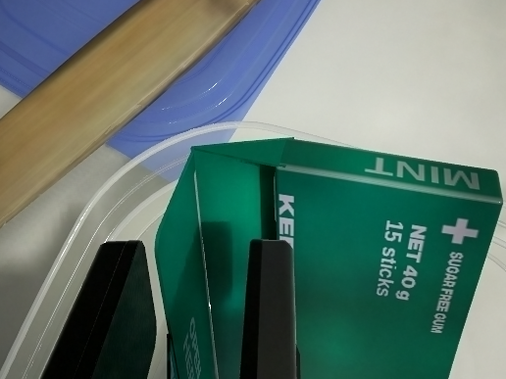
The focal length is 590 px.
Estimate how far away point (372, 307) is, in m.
0.121
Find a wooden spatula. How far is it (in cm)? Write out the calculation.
Position in the image: (97, 107)
Opposite edges: (71, 55), (128, 123)
Span in the image = sqrt((128 - 71)**2 + (123 - 55)**2) = 89 px
Physical span ~ 2.7 cm
Distance from the camera = focal length * physical span / span in the image = 590 * 2.7 / 89 = 17.9 cm
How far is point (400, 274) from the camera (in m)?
0.114
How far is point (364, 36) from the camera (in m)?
0.195
